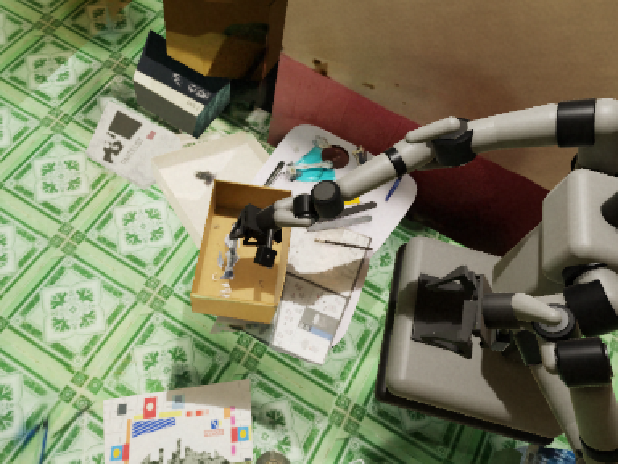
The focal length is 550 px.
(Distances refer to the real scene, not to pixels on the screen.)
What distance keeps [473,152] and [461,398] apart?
2.144ft

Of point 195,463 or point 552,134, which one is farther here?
point 195,463

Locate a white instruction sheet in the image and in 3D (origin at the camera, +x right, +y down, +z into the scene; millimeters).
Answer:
(314,277), at (13, 115, 1375)

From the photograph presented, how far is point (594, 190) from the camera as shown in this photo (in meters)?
1.02

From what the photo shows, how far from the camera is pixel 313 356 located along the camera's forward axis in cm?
127.9

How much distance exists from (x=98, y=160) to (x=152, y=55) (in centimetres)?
39.6

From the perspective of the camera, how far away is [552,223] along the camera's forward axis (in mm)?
1069

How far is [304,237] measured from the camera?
4.673ft

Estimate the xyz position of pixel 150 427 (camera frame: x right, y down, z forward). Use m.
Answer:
(-0.403, 0.497, 1.375)

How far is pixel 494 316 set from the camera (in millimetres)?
847

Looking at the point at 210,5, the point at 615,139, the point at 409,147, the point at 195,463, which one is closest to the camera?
the point at 615,139

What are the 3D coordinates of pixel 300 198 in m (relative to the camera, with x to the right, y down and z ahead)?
(-0.020, -0.071, 1.182)

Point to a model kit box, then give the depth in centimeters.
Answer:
[190,103], 175.0 centimeters

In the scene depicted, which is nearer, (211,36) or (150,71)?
(211,36)

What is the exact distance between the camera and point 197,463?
1.35 meters

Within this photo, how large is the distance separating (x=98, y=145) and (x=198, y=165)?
1.122 feet

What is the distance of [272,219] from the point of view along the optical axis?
118.9 cm

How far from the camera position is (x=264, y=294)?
4.363ft

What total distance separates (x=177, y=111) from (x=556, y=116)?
115.8 centimetres
